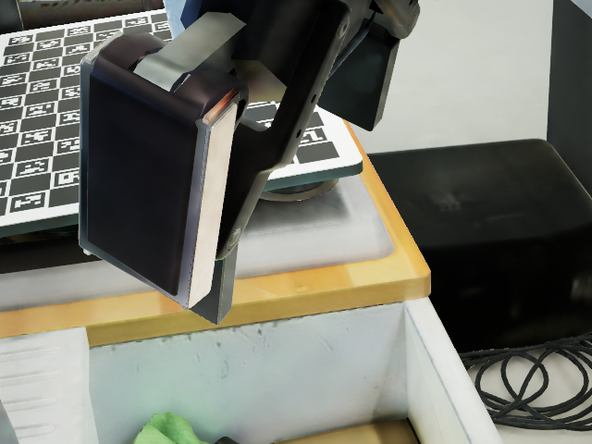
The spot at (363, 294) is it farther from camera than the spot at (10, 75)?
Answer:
no
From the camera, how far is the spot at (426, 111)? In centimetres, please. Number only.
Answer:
212.5
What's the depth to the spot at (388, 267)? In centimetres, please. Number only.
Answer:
51.0
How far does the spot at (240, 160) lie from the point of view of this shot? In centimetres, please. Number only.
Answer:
25.1
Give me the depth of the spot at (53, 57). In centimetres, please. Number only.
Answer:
69.0
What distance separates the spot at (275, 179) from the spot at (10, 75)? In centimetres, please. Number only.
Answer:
25.0
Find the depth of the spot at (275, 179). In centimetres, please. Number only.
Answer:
50.0
